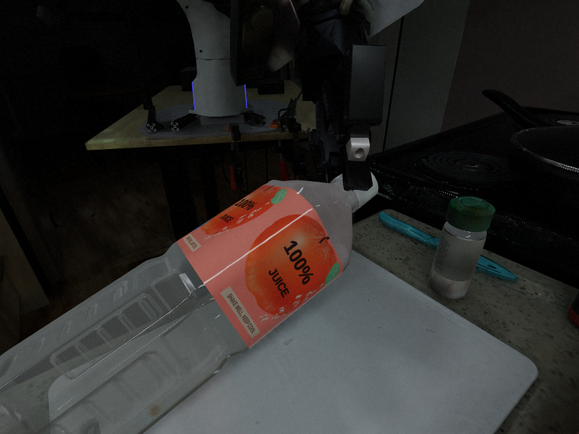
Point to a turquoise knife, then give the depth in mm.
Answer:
(402,226), 489 mm

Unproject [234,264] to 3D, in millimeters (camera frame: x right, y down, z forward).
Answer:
(-33, 29, 186)

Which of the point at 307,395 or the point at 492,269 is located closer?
the point at 307,395

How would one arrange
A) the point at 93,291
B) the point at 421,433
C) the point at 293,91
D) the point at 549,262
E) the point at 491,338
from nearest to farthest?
the point at 421,433, the point at 491,338, the point at 549,262, the point at 293,91, the point at 93,291

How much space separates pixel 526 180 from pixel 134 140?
810 mm

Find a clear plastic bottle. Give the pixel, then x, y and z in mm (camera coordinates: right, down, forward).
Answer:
[145,317], at (-81, 56, 170)

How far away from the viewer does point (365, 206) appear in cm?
61.4

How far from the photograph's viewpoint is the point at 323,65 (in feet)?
0.972

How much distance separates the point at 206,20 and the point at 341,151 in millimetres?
685

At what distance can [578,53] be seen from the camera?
1482mm

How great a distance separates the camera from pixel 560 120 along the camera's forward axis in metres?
0.832

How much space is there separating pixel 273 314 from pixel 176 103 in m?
1.231

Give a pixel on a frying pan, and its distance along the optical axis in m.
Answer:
[546,187], 0.404 m

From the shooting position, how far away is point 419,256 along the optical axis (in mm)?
444

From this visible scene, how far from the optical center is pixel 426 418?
251 millimetres

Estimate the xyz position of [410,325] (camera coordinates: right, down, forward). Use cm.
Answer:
(12.2, 11.1, 33.0)

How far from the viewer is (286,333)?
0.319 m

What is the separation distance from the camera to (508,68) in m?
1.688

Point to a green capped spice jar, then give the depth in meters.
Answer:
(455, 254), 0.343 meters

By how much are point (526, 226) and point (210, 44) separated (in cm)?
75.3

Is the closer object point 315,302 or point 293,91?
point 315,302
